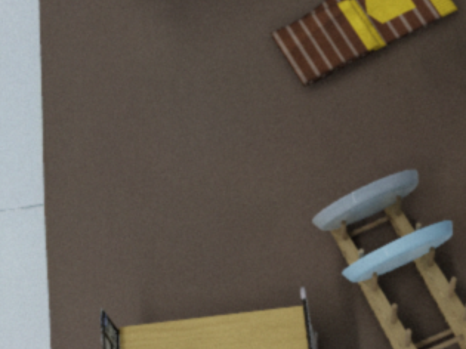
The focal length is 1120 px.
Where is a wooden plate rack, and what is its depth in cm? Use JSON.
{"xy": [443, 289], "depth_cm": 177.7}
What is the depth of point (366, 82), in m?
2.022
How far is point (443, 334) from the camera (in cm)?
181.8
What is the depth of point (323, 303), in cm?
189.0
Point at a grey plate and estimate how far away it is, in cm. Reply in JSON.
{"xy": [358, 207], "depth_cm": 177.4}
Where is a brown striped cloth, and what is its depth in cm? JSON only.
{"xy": [314, 55], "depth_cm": 204.3}
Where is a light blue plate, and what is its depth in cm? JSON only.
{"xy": [392, 258], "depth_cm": 167.9}
